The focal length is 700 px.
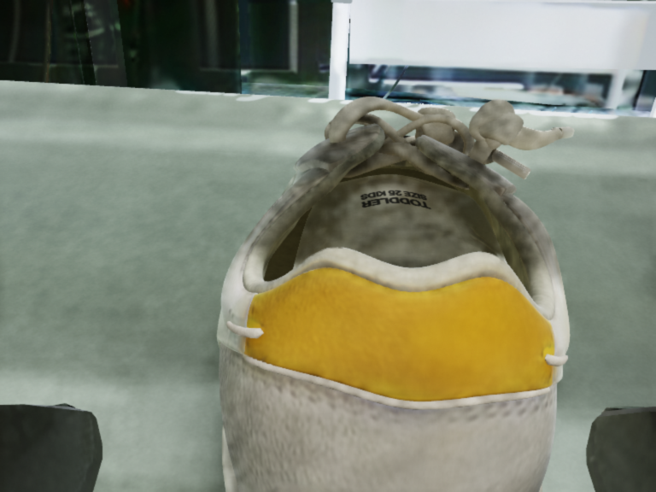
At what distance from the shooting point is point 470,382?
95 mm

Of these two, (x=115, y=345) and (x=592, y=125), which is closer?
(x=115, y=345)

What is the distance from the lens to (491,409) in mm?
97

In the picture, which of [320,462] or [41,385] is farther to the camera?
[41,385]

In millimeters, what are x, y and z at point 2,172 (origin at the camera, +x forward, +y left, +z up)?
(275, 129, 29)

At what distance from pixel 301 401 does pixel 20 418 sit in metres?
0.037

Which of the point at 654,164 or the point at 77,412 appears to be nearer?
the point at 77,412

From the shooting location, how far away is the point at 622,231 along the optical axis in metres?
0.250

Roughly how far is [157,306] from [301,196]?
88mm

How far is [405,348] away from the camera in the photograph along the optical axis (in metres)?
0.093

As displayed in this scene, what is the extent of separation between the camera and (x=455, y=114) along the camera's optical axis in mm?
313

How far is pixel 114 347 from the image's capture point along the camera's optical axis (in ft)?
0.617

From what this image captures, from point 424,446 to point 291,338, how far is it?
0.077 feet

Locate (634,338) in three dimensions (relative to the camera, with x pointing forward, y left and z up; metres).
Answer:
(0.198, -0.087, -0.026)

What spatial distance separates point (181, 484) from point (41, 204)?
14.4cm

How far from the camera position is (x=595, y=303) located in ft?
0.694

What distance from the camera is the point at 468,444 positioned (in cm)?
9.6
